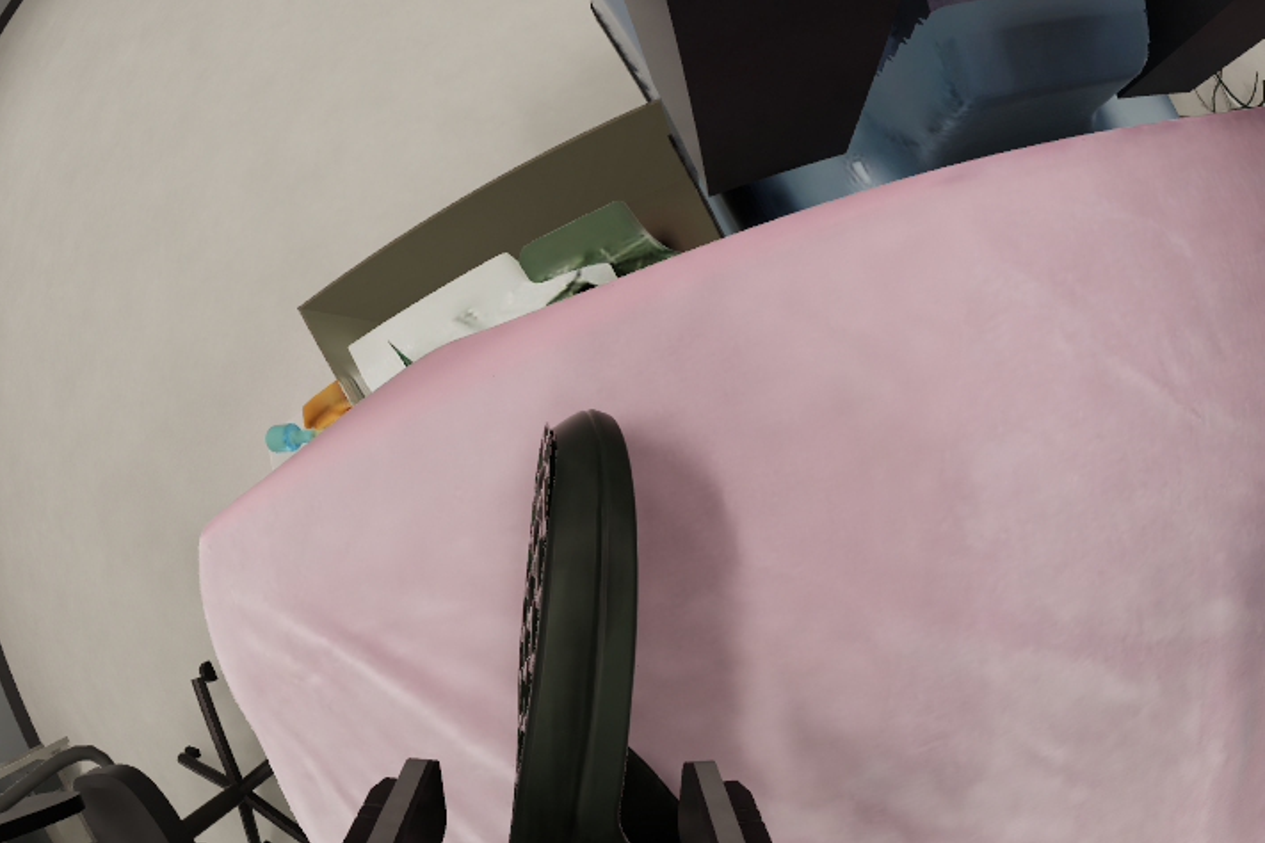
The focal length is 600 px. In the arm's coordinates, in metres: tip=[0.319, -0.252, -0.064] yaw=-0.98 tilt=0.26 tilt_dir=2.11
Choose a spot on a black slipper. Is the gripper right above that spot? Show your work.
Black slipper: at (579, 783)
Going straight down, the gripper lands at: (572, 776)
Gap right in the image ~ 0.002 m
Gap up in the image ~ -0.003 m
Image right, in the arm's axes = (cos(yaw), sin(yaw)) = (cos(-0.98), sin(-0.98)) = (0.557, -0.830)
Image up, in the arm's axes = (-sin(yaw), cos(yaw)) = (0.830, 0.557)
Move = gap right * image right + gap up * image up = 0.002 * (0.557, -0.830) + (-0.003) * (0.830, 0.557) = (-0.001, -0.003) m
Target = tip + move = (0.319, -0.252) + (-0.001, -0.003) = (0.318, -0.255) m
Distance to move = sqrt((-0.001)**2 + (-0.003)**2) = 0.003 m
Lined up (within 0.02 m)? 0.003 < 0.02, so yes
